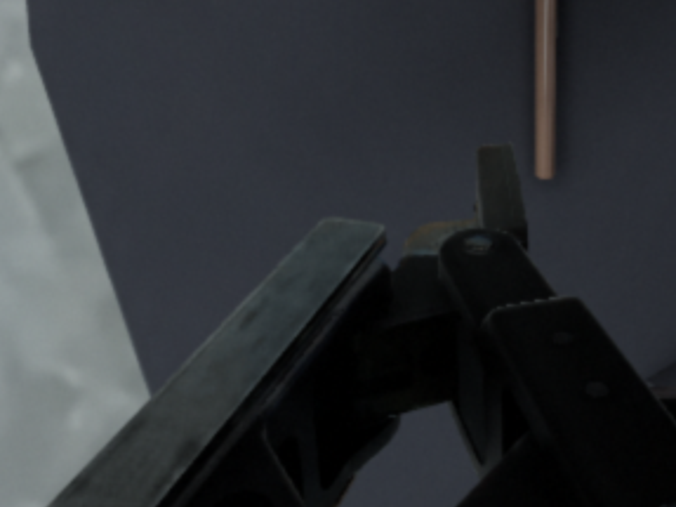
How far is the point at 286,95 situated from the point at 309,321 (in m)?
0.350

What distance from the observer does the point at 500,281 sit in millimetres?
113

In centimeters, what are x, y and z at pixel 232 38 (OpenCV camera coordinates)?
(-5.2, -10.7, 43.4)

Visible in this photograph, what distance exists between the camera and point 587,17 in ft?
1.323

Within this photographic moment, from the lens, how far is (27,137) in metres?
1.004

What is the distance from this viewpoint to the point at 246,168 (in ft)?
1.509

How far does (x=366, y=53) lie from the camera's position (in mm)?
426

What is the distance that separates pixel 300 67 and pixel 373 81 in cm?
3.7

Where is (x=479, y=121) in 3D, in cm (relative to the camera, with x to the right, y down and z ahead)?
(7.1, -6.6, 43.1)

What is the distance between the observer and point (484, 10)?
0.409m

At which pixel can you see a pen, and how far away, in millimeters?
(547, 112), 415 millimeters

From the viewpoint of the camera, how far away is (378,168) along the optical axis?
1.473 feet

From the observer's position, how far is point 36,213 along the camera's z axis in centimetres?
104.0
